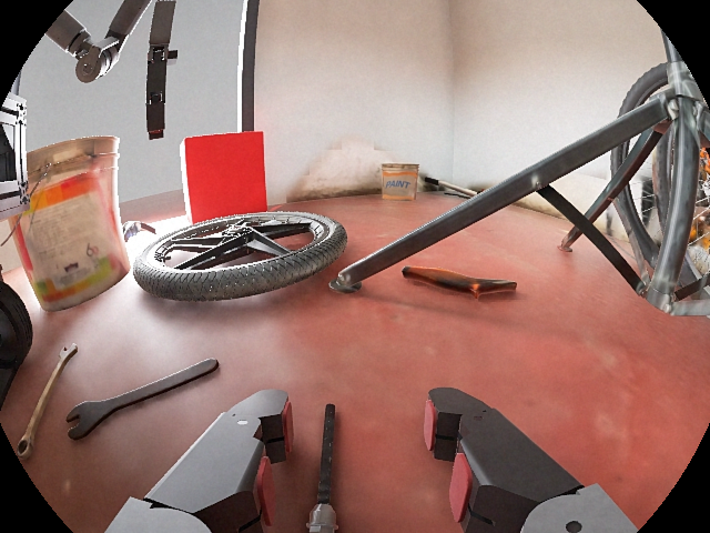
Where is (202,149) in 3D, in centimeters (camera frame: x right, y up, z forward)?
(-52.9, 40.6, 76.2)

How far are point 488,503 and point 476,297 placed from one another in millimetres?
355

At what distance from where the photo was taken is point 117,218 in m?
0.44

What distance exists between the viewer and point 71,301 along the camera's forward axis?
0.32m

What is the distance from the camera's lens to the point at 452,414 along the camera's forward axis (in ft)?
0.46

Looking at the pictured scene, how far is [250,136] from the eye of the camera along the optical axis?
2.815 feet

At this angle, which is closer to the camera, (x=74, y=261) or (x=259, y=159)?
(x=74, y=261)

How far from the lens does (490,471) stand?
0.07m

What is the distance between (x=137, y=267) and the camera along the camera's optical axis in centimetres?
38.0

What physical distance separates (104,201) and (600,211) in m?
1.07

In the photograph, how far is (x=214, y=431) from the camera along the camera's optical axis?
0.357 feet

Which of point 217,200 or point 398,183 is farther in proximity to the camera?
point 398,183

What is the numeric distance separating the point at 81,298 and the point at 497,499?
67.0cm

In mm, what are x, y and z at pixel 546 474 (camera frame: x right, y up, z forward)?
(74, -81, 62)

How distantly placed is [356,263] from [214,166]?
740 mm

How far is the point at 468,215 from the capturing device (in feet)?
0.98

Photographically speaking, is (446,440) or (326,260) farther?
(326,260)
